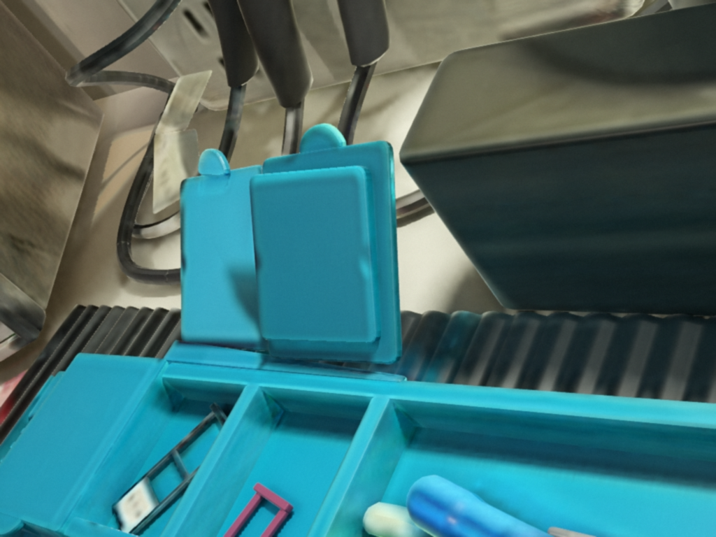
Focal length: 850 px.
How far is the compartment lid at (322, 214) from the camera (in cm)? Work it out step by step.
True span ≈ 5.6 cm
Edges: (319, 124), (329, 361)
Apparent span = √((329 − 319)² + (361 − 124)²) = 237 px
Depth = focal length × true span ÷ apparent span = 850 × 5.6 ÷ 237 = 20.1 cm
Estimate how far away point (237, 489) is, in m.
0.205
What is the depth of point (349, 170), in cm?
19.0
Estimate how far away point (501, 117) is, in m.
0.167
